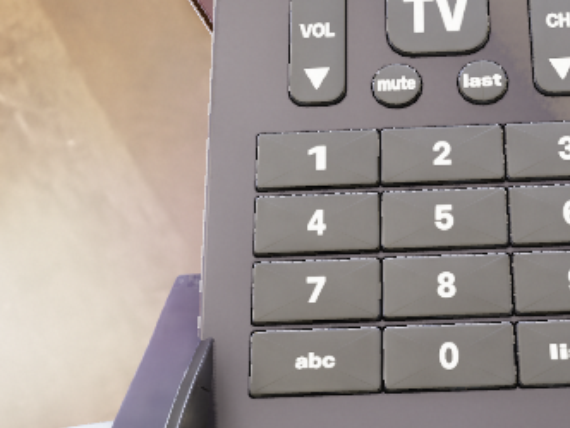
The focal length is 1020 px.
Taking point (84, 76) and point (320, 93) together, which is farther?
point (84, 76)

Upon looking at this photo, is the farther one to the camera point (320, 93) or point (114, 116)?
point (114, 116)

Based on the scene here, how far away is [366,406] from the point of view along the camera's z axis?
0.347ft

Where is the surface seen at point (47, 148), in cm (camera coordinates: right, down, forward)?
(-6.6, -1.8, 29.7)

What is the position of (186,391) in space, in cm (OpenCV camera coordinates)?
(-1.0, 1.8, 10.4)

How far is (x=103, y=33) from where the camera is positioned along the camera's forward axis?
0.31 meters

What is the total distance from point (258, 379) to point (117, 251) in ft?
0.59

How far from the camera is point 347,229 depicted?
112mm

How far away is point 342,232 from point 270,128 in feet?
0.05

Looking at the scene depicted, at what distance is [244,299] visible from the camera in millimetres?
112

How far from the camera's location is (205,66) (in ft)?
0.98

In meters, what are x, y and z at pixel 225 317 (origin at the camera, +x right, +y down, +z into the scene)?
(-0.006, 0.011, 0.112)

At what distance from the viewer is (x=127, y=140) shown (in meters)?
0.29

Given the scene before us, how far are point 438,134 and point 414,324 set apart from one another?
2.2 cm

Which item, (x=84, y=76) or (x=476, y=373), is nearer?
(x=476, y=373)

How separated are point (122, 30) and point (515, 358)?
22.5 cm

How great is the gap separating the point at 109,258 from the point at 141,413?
0.600 feet

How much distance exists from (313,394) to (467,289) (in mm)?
20

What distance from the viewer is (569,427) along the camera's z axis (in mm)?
101

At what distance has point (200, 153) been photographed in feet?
0.95

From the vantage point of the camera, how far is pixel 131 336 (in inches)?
10.80
